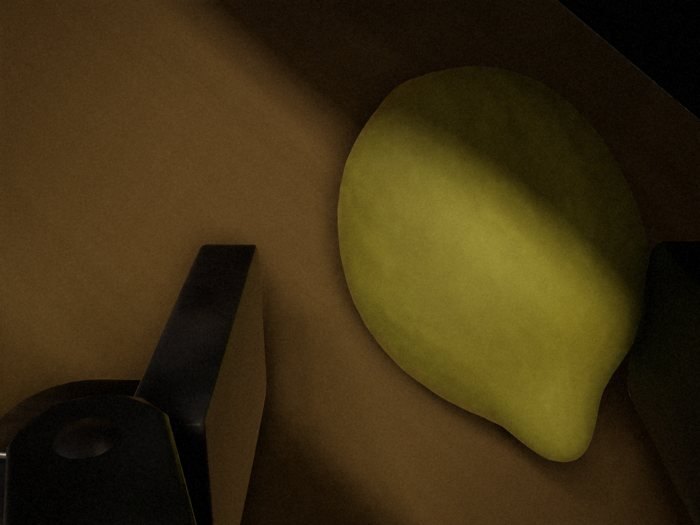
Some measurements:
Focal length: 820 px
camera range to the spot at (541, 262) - 9.1 cm.
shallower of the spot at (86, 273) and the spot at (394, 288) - The spot at (394, 288).
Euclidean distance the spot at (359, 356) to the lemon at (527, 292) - 3.9 cm.
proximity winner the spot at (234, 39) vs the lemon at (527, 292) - The lemon at (527, 292).
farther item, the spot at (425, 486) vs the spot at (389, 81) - The spot at (389, 81).
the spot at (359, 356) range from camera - 12.4 cm.
